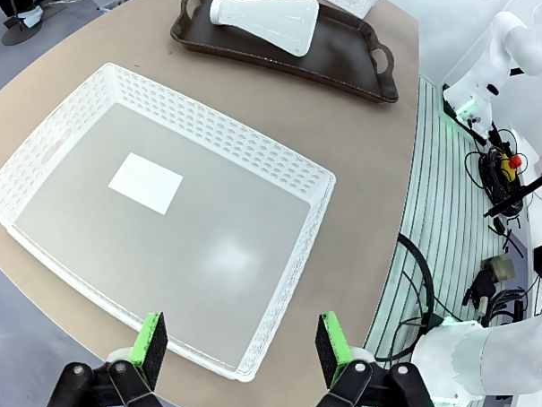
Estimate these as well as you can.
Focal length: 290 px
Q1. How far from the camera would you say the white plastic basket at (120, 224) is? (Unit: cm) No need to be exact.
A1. about 19 cm

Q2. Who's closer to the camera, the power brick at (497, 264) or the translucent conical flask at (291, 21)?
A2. the translucent conical flask

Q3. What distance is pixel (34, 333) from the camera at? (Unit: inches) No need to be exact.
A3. about 31 in

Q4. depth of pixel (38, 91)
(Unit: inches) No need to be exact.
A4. about 11 in

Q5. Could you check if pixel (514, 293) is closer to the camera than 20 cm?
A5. no

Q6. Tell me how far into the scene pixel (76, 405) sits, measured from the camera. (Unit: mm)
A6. about 71 mm

